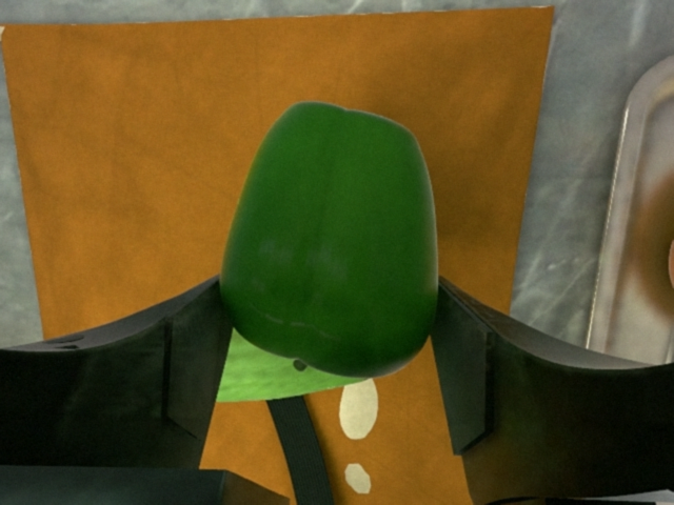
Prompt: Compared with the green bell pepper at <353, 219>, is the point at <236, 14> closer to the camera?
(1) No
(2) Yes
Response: (1) No

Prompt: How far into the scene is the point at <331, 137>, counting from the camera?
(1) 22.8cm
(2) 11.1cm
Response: (2) 11.1cm

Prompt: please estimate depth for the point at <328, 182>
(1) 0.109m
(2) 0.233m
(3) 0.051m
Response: (1) 0.109m

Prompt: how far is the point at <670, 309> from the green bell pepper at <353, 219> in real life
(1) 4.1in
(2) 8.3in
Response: (2) 8.3in

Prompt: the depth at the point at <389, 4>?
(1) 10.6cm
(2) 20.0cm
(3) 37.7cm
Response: (2) 20.0cm

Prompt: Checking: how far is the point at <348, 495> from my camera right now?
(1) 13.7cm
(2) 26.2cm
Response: (2) 26.2cm

